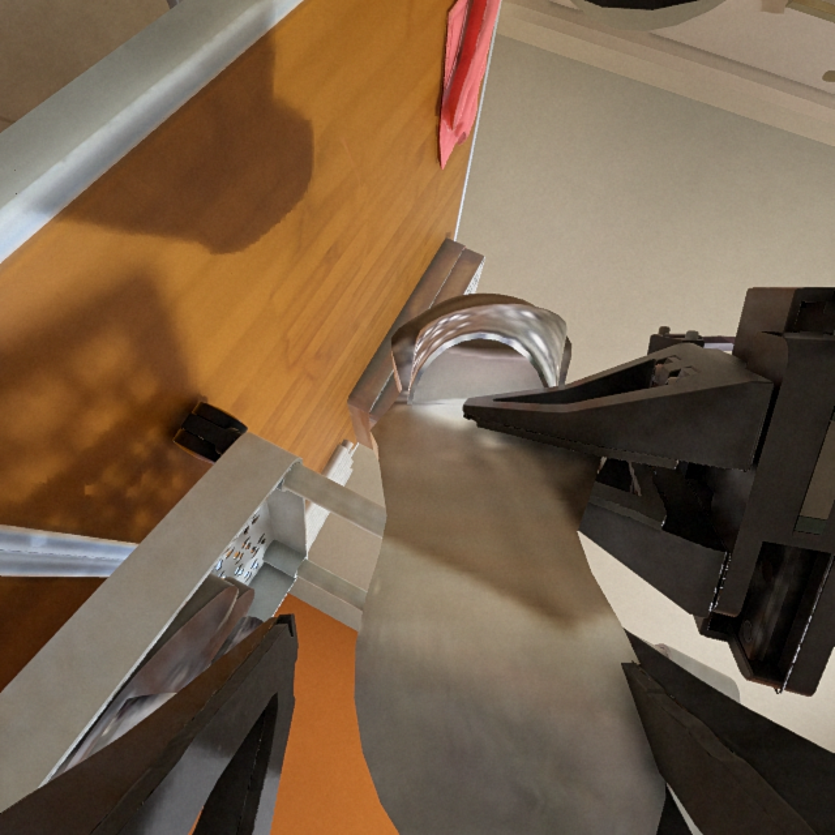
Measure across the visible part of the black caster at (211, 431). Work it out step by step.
Physical size ≈ 3.1 cm
Endpoints: (193, 456), (226, 411)
Size in the image = √((226 − 193)² + (456 − 411)²) = 56 px
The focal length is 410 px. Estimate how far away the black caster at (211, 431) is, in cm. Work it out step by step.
Depth = focal length × physical size ÷ size in the image = 410 × 3.1 ÷ 56 = 22.7 cm
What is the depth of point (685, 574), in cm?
10.6
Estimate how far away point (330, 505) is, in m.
0.225
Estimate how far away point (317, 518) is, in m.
0.625
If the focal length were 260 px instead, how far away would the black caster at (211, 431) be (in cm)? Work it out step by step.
Depth = focal length × physical size ÷ size in the image = 260 × 3.1 ÷ 56 = 14.4 cm
